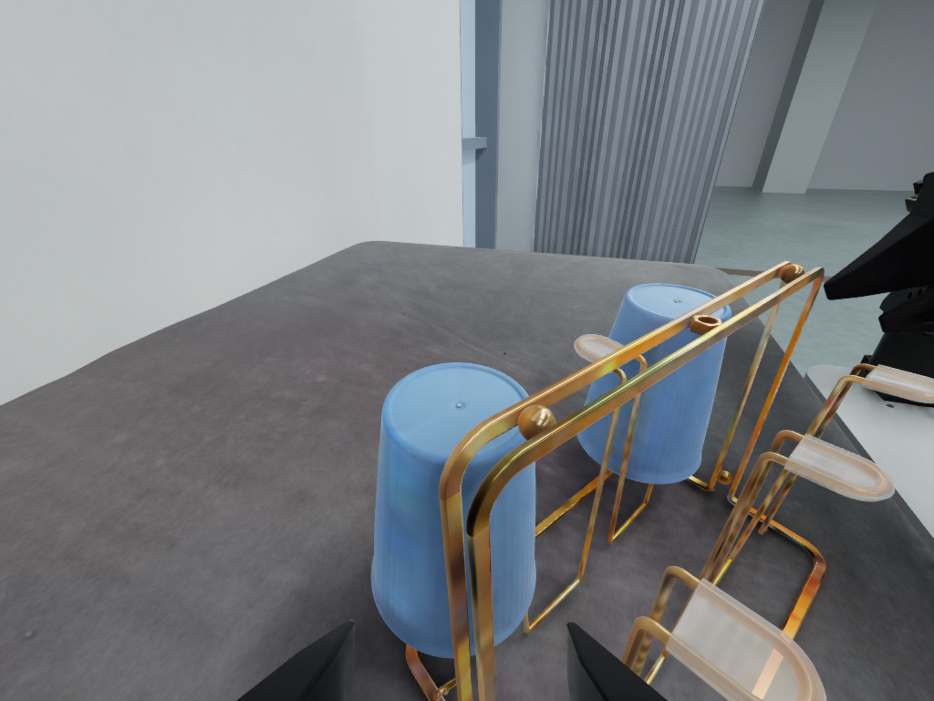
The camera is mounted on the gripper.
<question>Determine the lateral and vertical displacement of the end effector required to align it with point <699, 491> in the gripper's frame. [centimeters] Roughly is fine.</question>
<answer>Go 17 centimeters to the right and 4 centimeters down.</answer>
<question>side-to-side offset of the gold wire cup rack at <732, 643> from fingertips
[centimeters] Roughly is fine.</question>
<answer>Should be 6 centimeters to the right.</answer>
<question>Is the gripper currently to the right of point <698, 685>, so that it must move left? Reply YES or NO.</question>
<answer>NO</answer>
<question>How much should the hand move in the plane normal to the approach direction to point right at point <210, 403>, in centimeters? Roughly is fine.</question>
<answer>To line the gripper up with point <210, 403> in its own frame, it should move 25 centimeters to the left and 2 centimeters up.</answer>
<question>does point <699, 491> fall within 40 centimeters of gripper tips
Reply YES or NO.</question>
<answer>YES</answer>
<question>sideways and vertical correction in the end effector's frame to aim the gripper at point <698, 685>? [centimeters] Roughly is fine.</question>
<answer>Aligning the claw with point <698, 685> in the end effector's frame takes 11 centimeters to the right and 10 centimeters down.</answer>
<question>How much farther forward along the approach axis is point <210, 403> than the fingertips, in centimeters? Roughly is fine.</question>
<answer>Close to 32 centimeters.</answer>
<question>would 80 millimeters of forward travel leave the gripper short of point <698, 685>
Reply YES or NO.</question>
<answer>YES</answer>
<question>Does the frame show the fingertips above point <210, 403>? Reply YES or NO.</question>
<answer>NO.</answer>
